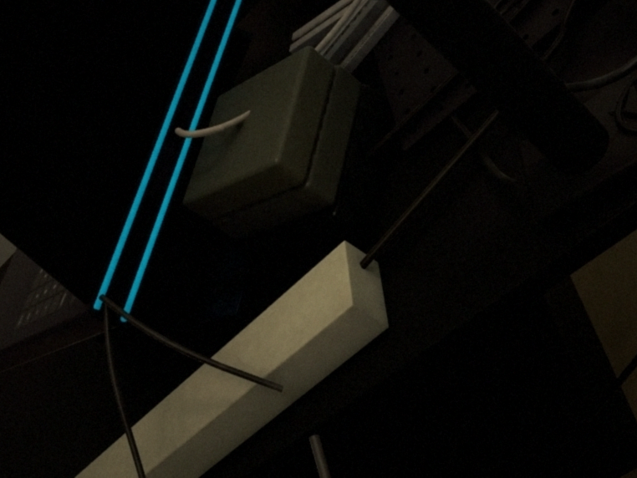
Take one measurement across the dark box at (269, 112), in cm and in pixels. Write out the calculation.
Real size: about 11.8 cm
Edges: (237, 209), (288, 56)
Apparent size = sqrt((288 - 237)^2 + (209 - 56)^2) = 161 px
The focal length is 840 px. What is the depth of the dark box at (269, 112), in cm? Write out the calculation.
Depth = focal length * real size / apparent size = 840 * 11.8 / 161 = 61.6 cm
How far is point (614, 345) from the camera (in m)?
1.326
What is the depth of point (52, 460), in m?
0.797
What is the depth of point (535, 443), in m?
0.777
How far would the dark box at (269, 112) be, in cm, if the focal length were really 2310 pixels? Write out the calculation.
Depth = focal length * real size / apparent size = 2310 * 11.8 / 161 = 169.3 cm
